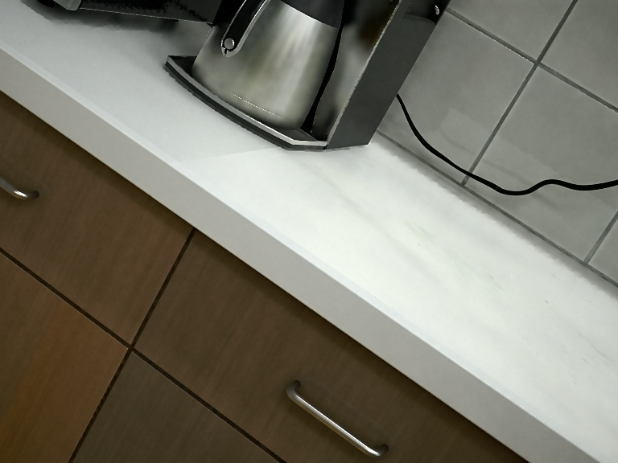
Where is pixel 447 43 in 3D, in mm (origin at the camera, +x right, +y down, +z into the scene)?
(194, -265, 1552)

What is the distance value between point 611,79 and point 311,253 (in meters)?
0.656

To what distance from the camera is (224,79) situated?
126.5cm

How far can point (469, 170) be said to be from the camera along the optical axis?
5.133ft

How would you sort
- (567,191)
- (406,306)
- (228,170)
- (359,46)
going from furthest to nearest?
(567,191) > (359,46) > (228,170) > (406,306)

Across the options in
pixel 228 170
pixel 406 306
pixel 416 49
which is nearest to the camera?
pixel 406 306

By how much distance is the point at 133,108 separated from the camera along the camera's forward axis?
1.125 meters

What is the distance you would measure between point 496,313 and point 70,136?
1.525 feet

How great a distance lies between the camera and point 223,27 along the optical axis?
1.279 m

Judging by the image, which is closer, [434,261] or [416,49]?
[434,261]

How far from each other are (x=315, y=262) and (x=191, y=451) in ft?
0.818

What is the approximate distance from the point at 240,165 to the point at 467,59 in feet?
1.747

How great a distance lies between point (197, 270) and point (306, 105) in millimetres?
322

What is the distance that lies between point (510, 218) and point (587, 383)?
0.500 metres

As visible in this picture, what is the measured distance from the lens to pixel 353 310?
0.982 meters

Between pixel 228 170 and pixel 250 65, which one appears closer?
pixel 228 170

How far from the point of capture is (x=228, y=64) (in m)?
1.262

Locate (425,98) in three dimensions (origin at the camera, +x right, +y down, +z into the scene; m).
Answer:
(0.166, -0.190, 1.573)

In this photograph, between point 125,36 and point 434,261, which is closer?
point 434,261

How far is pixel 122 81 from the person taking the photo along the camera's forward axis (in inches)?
46.82

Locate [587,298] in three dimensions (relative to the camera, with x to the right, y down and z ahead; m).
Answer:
(0.346, 0.084, 1.373)

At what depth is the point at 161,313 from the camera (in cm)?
108.9

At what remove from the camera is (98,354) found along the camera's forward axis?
1.122m
